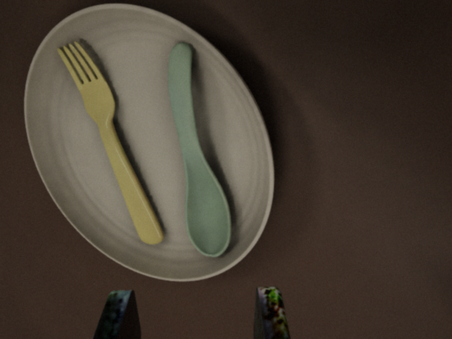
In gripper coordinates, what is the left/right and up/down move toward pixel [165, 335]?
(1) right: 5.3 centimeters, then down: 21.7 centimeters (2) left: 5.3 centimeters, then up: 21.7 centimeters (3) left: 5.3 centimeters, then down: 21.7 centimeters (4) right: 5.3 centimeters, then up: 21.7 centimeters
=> (3)
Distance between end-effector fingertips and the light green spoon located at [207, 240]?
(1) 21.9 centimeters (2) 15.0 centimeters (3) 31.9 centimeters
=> (2)
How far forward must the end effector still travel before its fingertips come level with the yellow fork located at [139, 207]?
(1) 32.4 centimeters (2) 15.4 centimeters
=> (2)
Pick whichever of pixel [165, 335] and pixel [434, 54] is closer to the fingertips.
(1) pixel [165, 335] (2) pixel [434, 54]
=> (2)
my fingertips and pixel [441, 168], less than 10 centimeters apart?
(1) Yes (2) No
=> (2)
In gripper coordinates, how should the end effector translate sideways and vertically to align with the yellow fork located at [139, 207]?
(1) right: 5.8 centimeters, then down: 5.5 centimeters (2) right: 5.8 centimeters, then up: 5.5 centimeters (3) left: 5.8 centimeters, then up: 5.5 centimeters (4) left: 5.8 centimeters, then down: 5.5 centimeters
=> (4)
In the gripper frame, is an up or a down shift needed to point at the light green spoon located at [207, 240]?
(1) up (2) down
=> (2)
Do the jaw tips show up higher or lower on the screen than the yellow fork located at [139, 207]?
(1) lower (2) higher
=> (1)
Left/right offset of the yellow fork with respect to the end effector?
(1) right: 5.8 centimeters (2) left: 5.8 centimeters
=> (2)
